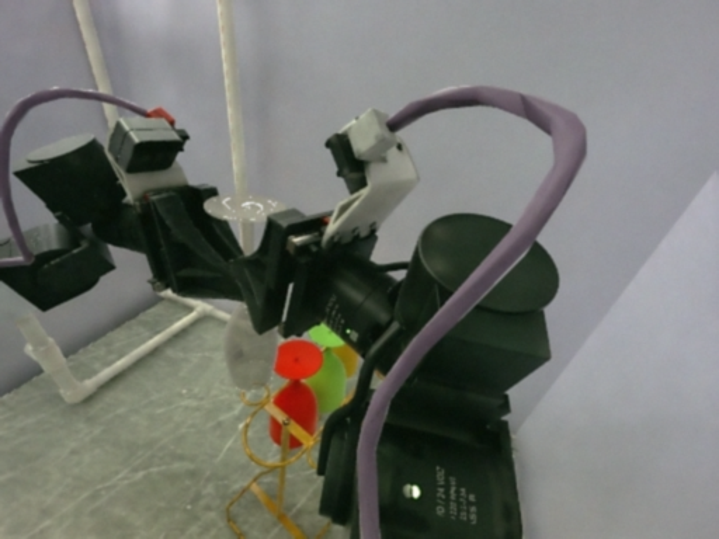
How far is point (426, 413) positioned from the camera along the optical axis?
14.4 centimetres

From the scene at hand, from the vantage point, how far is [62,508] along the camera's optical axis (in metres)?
0.506

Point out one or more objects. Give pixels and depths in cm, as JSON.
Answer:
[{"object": "gold wine glass rack", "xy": [295, 428], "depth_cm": 35.3}]

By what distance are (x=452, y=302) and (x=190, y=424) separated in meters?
0.786

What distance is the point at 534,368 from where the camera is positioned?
0.097 metres

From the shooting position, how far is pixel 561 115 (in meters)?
0.078

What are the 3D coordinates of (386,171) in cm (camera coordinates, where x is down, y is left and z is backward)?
(-5.6, -1.6, -16.6)

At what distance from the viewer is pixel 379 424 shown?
9.3cm

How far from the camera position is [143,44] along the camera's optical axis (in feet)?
2.168

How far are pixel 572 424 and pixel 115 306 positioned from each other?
3.980 ft

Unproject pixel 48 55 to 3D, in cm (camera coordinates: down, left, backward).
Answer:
(-44.6, 64.8, -60.6)

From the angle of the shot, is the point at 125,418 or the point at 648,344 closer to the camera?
the point at 648,344

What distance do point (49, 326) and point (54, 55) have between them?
2.042 ft

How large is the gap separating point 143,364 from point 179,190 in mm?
710

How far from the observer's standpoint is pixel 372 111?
136 millimetres

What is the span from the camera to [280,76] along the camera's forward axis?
0.589m

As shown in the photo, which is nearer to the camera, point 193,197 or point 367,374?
point 367,374

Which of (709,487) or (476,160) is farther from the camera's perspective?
(476,160)
